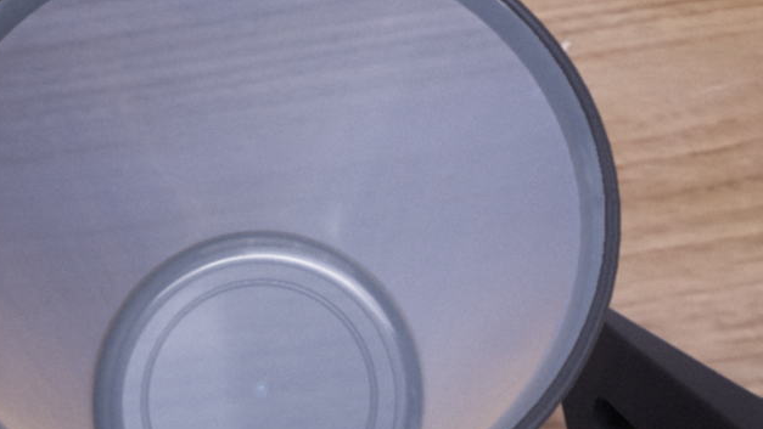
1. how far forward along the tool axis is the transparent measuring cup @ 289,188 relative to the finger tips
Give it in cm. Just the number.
4
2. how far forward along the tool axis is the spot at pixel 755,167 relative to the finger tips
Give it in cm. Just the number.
8
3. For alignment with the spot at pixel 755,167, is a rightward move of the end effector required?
yes
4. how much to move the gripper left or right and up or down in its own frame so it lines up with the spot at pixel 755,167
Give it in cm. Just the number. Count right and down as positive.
12, 2
